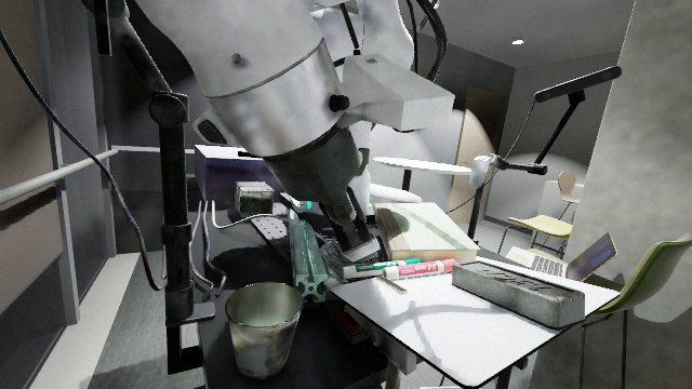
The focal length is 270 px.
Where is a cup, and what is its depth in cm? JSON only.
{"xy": [257, 338], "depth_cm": 22.6}
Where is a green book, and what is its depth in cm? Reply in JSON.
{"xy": [404, 231], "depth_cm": 47.6}
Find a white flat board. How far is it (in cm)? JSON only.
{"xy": [423, 322], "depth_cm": 26.2}
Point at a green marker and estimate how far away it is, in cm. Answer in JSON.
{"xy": [367, 271], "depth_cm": 39.0}
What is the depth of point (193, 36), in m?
0.139
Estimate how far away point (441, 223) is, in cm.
51.2
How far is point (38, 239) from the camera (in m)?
1.243
